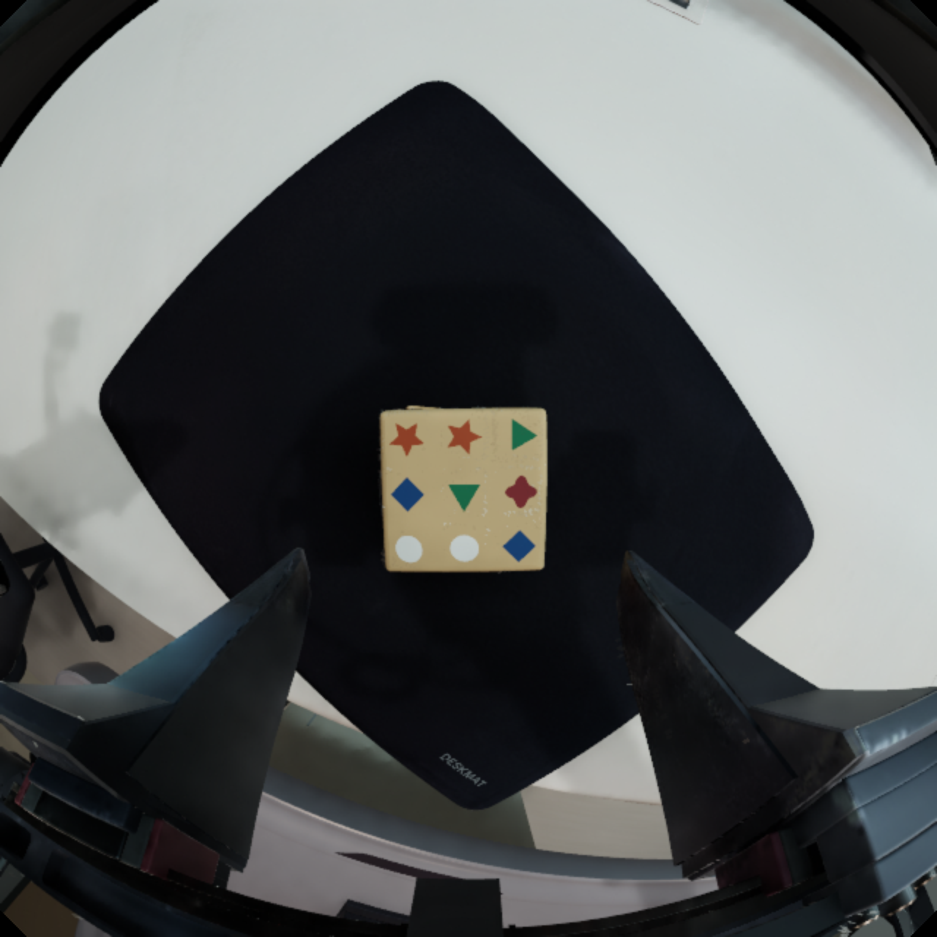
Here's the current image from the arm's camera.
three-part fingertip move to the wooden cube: right by 5 mm, up by 4 mm and forward by 48 mm
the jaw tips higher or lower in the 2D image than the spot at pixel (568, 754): higher
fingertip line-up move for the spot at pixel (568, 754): right by 63 mm and down by 183 mm
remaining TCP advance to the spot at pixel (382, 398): 112 mm
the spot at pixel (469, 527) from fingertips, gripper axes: right by 2 mm, down by 14 mm and forward by 41 mm
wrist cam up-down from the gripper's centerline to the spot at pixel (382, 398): up by 8 mm
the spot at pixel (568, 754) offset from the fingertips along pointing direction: 34 mm
